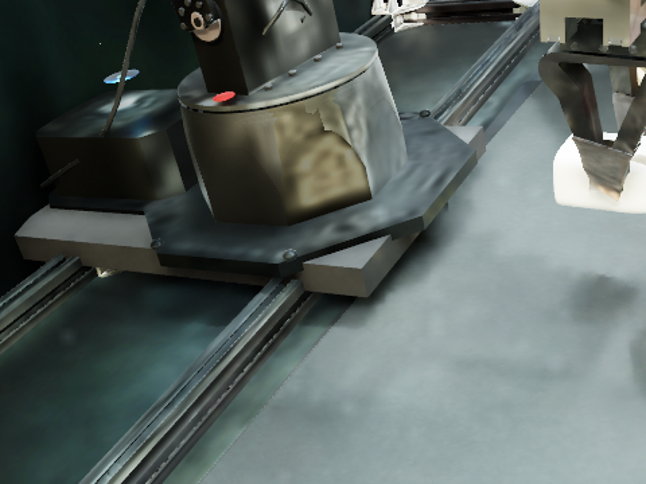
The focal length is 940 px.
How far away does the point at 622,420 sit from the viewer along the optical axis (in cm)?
39.7

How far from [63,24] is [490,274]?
35.0 centimetres

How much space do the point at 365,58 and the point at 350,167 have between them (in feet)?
0.212

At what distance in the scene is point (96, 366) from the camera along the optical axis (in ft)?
1.714

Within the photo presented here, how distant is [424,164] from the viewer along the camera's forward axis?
58.0 centimetres

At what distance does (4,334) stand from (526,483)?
1.082 feet

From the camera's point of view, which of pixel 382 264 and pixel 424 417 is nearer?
pixel 424 417

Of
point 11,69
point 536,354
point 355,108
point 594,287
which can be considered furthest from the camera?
point 11,69

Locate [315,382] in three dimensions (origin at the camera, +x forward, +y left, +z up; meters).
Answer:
(0.465, 0.004, -0.069)

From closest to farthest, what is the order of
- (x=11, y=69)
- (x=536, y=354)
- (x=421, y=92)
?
(x=536, y=354)
(x=11, y=69)
(x=421, y=92)

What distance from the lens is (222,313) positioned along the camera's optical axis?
544 mm

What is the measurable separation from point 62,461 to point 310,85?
23.6 cm

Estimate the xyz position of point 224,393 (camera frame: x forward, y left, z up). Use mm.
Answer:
(463, 48, -74)

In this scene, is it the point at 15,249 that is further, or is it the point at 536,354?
the point at 15,249

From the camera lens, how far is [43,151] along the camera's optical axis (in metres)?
0.648

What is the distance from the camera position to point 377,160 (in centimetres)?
55.5

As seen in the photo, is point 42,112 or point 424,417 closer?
point 424,417

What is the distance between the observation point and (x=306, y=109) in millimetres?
521

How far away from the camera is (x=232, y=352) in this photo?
0.469 metres

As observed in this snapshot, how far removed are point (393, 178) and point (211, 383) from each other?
0.614 feet

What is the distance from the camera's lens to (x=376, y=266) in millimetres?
508

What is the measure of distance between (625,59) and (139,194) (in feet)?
1.137

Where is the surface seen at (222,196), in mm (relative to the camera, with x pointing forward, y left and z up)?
(558, 59, 27)
